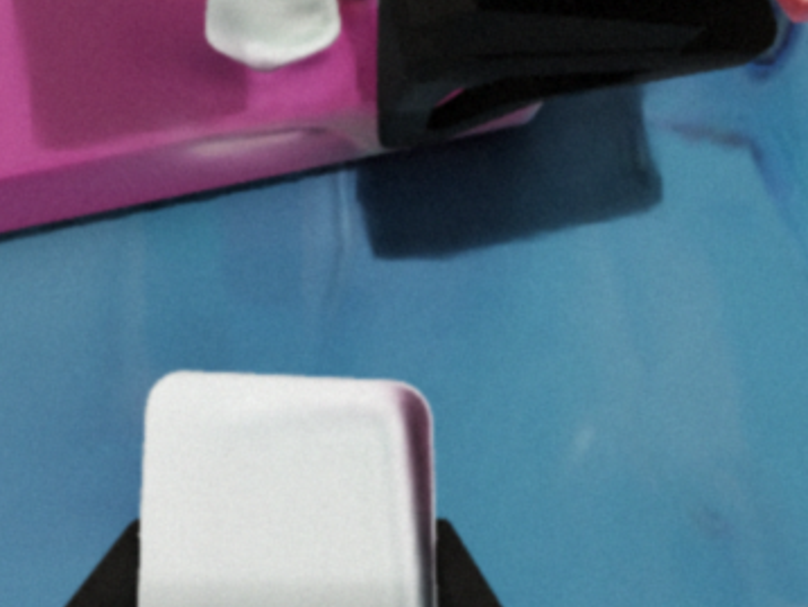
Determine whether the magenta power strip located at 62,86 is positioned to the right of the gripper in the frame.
No

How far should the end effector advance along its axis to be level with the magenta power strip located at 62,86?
87 mm

